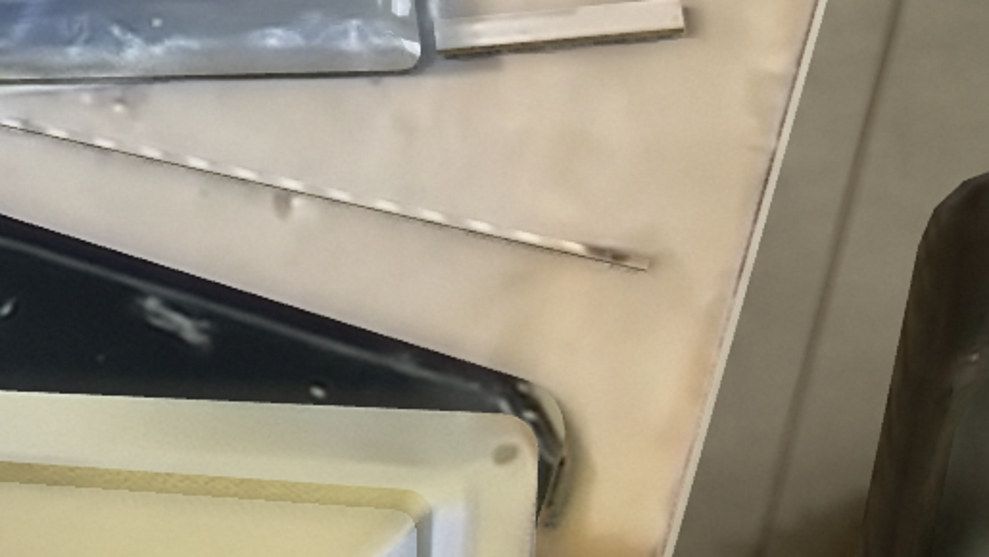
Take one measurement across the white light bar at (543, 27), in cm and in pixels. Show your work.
Physical span: about 7.4 cm
Opposite edges: (436, 37), (681, 15)
Span in pixels = sqrt((681 - 436)^2 + (37 - 15)^2) = 246 px
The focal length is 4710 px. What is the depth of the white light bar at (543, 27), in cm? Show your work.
Depth = focal length * physical span / span in pixels = 4710 * 7.4 / 246 = 141.7 cm
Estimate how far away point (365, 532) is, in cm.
132.7
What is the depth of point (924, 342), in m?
1.685
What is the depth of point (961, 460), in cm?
158.1
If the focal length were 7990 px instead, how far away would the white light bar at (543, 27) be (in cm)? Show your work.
Depth = focal length * physical span / span in pixels = 7990 * 7.4 / 246 = 240.3 cm
